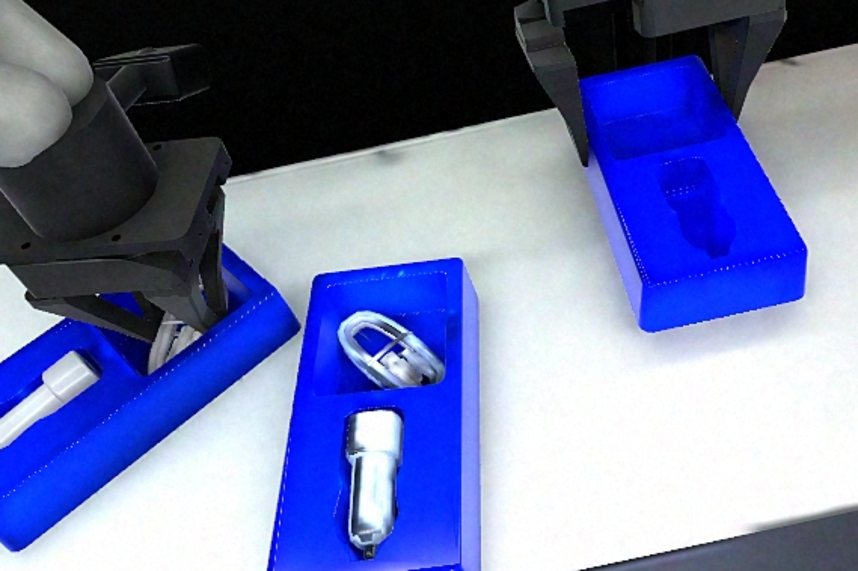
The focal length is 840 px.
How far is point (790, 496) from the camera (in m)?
0.35
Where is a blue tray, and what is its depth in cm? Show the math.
Pixel: (670, 256)
Edges: (601, 220), (761, 164)
Span in the image = √((761 - 601)² + (220 - 164)²) = 170 px
Physical span ≈ 8.4 cm
Distance from the camera = focal length × physical span / span in the image = 840 × 8.4 / 170 = 41.5 cm
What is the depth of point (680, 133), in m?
0.48
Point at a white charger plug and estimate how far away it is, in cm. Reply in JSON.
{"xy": [68, 383], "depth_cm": 39.6}
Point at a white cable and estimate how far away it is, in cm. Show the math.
Pixel: (421, 354)
Edges: (368, 378), (409, 331)
Span in the image = √((409 - 368)² + (378 - 331)²) = 62 px
Physical span ≈ 3.0 cm
Distance from the camera = focal length × physical span / span in the image = 840 × 3.0 / 62 = 40.6 cm
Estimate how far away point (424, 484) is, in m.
0.34
